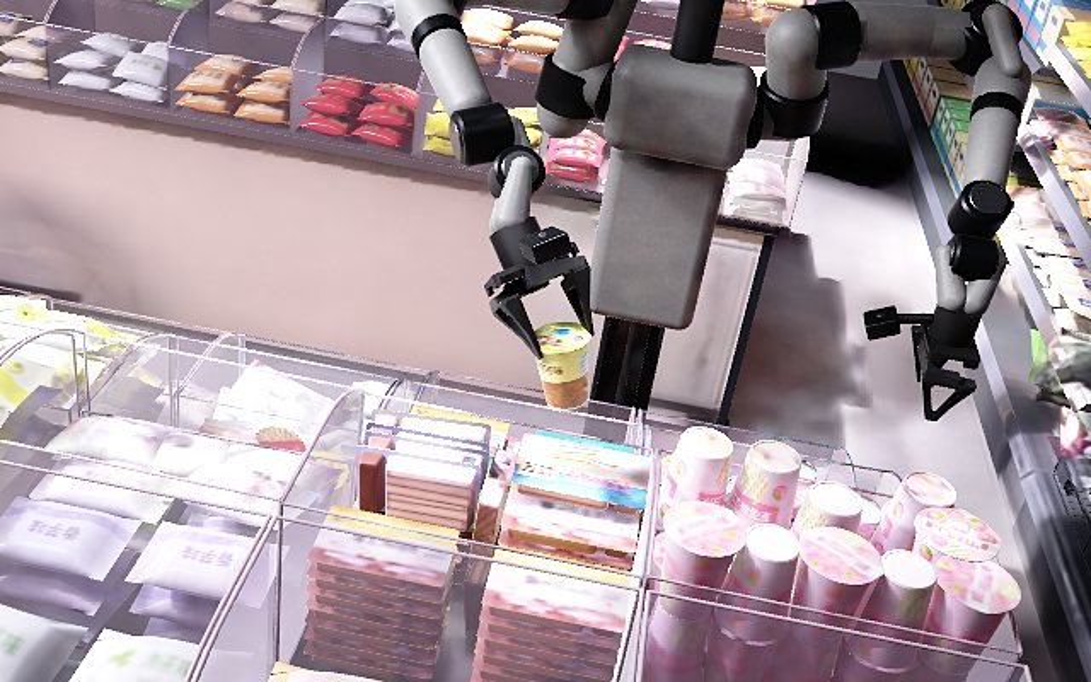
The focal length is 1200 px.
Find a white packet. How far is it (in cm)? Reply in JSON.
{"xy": [80, 437], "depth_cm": 118.9}
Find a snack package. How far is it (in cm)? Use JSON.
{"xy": [599, 478], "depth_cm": 108.5}
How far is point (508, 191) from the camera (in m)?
1.309
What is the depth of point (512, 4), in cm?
157.0
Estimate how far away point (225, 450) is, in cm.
122.1
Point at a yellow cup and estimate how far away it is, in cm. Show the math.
Position in the image: (559, 355)
Endpoints: (562, 322), (562, 410)
Size in the image = 410 - 322 = 88 px
Real size: about 9.9 cm
Distance from the camera = focal length * real size / size in the image = 1200 * 9.9 / 88 = 135.0 cm
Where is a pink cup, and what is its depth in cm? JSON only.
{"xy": [953, 537], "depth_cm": 98.5}
